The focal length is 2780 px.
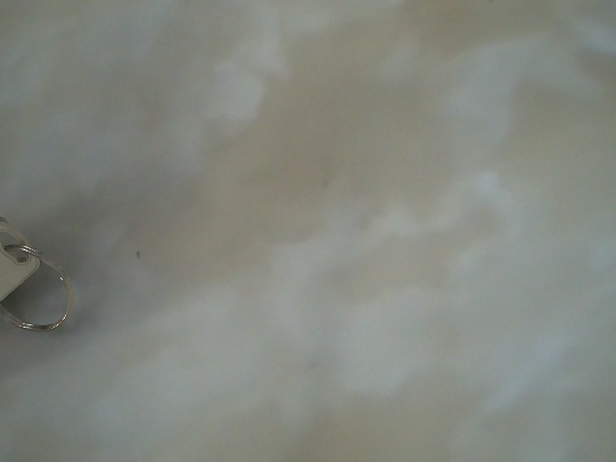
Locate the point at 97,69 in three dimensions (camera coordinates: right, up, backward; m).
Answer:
(-0.050, 0.038, -0.661)

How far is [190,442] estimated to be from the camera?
57.8 centimetres

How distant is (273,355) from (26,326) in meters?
0.061

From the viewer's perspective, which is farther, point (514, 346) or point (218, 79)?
point (218, 79)

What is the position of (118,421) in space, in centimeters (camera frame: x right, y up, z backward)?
(-4.0, -4.0, -58.9)

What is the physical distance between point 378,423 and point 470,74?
94 millimetres

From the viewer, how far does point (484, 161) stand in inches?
23.64

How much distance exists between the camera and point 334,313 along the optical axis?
1.928 ft

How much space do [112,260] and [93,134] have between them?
4.1 centimetres

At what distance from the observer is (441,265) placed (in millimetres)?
586

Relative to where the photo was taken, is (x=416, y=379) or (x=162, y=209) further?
(x=162, y=209)

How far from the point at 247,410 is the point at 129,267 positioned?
0.055 metres

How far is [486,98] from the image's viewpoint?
61.2 cm

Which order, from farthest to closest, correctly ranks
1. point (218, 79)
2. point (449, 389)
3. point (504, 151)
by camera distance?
point (218, 79) → point (504, 151) → point (449, 389)

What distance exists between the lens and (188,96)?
64.5 centimetres

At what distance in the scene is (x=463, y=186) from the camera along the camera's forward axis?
0.598 meters

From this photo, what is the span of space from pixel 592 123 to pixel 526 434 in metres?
0.080

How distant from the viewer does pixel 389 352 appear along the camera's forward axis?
576mm

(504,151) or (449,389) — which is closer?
(449,389)

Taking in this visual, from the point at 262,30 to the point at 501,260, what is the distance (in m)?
0.101

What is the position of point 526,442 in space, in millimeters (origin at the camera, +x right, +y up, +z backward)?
(43, -42, -549)

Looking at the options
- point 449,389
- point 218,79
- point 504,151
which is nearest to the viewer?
point 449,389

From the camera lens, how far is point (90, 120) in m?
0.651
